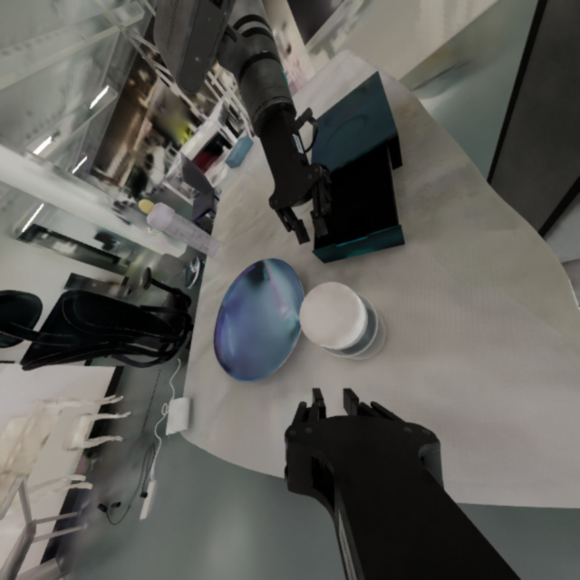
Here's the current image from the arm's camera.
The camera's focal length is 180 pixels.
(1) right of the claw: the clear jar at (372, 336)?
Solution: yes
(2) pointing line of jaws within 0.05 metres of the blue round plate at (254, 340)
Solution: no
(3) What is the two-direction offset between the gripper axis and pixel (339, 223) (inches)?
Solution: 2.2 inches right, then 9.7 inches up
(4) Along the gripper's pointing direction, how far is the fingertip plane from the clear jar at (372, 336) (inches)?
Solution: roughly 0.5 inches
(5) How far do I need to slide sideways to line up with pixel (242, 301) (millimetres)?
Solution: 155 millimetres left
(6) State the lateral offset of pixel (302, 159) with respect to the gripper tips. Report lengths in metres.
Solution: 0.025 metres left
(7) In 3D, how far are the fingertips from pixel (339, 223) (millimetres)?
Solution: roughly 292 millimetres
